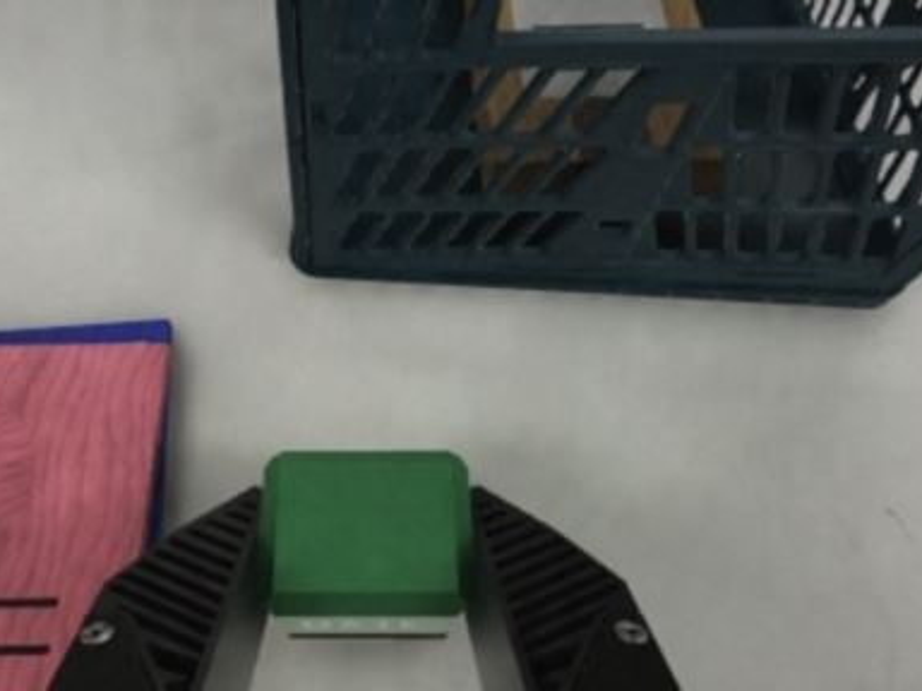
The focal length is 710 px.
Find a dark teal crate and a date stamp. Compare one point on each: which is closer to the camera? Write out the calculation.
Dark teal crate: pixel (800, 183), depth ≈ 27.0 cm
Date stamp: pixel (406, 521), depth ≈ 14.3 cm
Comparison: 14.3 < 27.0
Answer: date stamp
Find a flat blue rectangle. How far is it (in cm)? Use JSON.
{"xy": [157, 329], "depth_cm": 24.1}
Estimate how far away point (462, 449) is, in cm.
22.8
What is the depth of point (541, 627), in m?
0.117
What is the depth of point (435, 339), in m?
0.246
